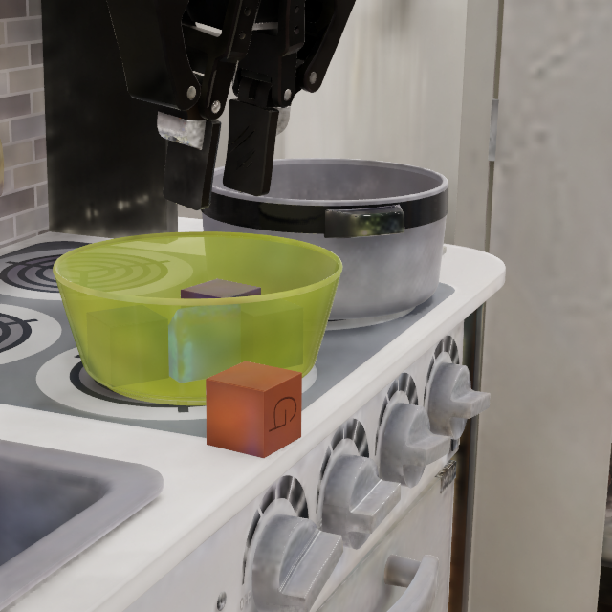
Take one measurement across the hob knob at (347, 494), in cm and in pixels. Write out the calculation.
Real span ≈ 2.9 cm
Edges: (328, 479), (381, 522)
Span in pixels = √((381 − 328)² + (522 − 479)²) = 68 px
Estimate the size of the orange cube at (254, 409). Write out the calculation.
Real span ≈ 3.5 cm
Edges: (206, 409), (301, 409)
Span in pixels = 301 − 206 = 95 px
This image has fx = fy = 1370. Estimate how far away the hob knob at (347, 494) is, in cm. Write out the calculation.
Depth = focal length × real span / span in pixels = 1370 × 2.9 / 68 = 58.4 cm
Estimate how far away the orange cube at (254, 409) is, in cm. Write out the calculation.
Depth = focal length × real span / span in pixels = 1370 × 3.5 / 95 = 50.5 cm
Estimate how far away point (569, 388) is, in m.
1.143
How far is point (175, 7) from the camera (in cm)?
50.6
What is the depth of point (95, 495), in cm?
46.0
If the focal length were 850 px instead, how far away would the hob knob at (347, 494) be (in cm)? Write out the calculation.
Depth = focal length × real span / span in pixels = 850 × 2.9 / 68 = 36.2 cm
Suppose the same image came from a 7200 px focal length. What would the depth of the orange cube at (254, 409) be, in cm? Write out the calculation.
Depth = focal length × real span / span in pixels = 7200 × 3.5 / 95 = 265.3 cm
